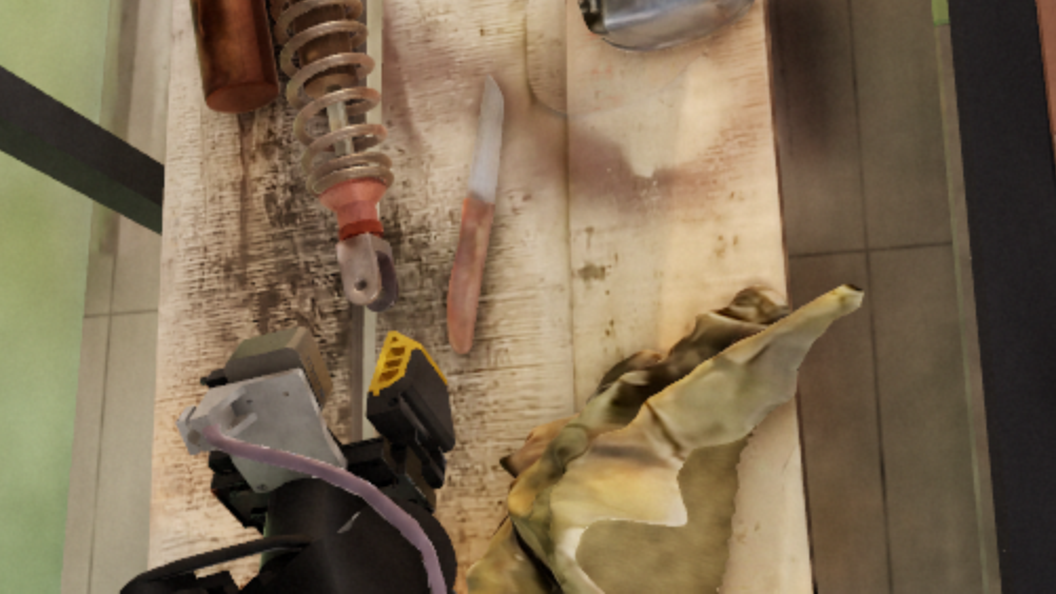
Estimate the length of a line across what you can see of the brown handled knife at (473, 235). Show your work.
True span ≈ 17.4 cm
Edges: (454, 349), (498, 86)
Span in the image = √((498 − 454)² + (349 − 86)²) = 267 px
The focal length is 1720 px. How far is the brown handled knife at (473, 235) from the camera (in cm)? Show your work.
Depth = focal length × true span / span in the image = 1720 × 17.4 / 267 = 112.1 cm
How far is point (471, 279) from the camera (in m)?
1.076
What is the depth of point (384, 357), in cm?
93.4
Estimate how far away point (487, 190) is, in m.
1.098
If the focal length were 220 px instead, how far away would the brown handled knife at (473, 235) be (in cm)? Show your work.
Depth = focal length × true span / span in the image = 220 × 17.4 / 267 = 14.3 cm
